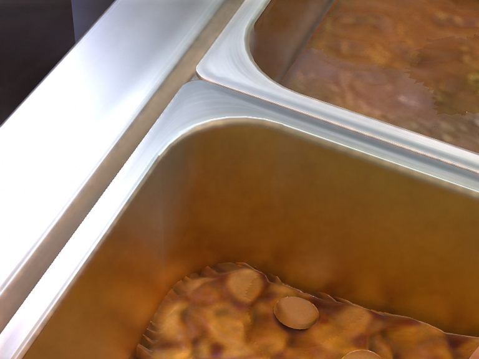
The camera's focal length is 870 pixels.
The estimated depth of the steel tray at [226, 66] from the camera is 20 inches.
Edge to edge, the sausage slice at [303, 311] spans 1 inch.
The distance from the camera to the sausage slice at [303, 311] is 21 inches.
